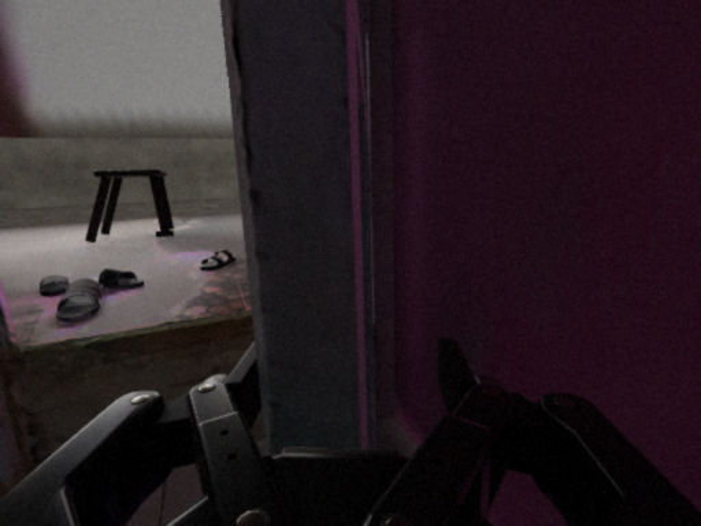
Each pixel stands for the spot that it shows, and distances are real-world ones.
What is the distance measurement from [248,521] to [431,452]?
4.0 centimetres

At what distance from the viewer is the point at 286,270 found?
0.407 feet

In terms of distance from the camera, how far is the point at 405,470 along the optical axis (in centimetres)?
7.5

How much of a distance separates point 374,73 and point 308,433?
2.825ft

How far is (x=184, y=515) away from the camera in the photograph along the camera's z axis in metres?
0.074

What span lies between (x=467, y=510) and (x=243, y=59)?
0.130m

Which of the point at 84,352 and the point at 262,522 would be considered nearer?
the point at 262,522

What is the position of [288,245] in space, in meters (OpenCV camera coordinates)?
(-0.021, -0.006, 0.122)

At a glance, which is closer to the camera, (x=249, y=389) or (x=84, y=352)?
(x=249, y=389)

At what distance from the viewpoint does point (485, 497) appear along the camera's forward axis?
90 millimetres

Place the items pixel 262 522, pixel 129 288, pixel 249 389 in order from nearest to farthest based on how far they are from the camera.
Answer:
pixel 262 522 → pixel 249 389 → pixel 129 288

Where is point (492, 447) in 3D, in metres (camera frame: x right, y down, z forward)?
(0.035, 0.046, 0.090)

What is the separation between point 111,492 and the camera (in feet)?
0.303

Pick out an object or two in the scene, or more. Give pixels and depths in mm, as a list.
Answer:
- dark sandal (49, 288): 1247 mm
- slide sandal (81, 289): 1056 mm

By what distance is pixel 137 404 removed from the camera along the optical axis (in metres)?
0.107

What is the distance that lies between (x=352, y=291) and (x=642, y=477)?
85mm

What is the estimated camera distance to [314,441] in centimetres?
13.9

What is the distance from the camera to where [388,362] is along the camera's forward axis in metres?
1.009
